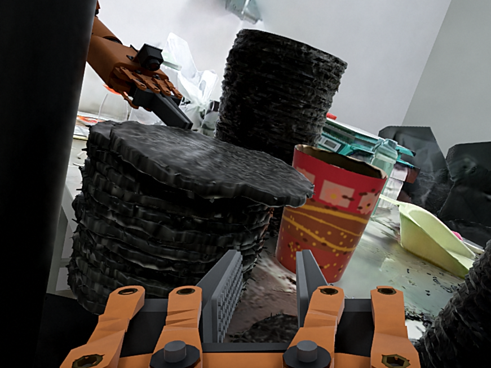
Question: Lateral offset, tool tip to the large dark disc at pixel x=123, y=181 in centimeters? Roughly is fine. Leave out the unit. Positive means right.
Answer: -14

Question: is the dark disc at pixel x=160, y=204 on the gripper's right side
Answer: Nope.

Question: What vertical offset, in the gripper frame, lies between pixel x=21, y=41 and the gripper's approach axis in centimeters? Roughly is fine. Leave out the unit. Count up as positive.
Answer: 16

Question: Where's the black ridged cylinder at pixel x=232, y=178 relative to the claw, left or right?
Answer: left

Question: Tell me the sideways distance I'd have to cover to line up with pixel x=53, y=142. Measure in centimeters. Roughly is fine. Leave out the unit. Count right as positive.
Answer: -23

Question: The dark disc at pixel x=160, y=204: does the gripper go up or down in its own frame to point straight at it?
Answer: up

